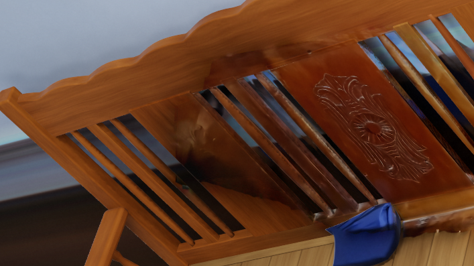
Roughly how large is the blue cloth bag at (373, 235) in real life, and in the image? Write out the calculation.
Real span ~ 20.2 cm
Edges: (333, 255), (400, 223)
Span in pixels = sqrt((400 - 333)**2 + (255 - 223)**2) = 74 px
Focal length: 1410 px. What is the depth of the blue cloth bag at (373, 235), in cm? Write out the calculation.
Depth = focal length * real span / span in pixels = 1410 * 20.2 / 74 = 384.9 cm
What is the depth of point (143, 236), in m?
4.074
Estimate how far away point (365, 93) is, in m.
3.274
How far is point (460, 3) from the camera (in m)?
2.946
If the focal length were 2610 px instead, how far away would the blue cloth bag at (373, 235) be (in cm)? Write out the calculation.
Depth = focal length * real span / span in pixels = 2610 * 20.2 / 74 = 712.5 cm
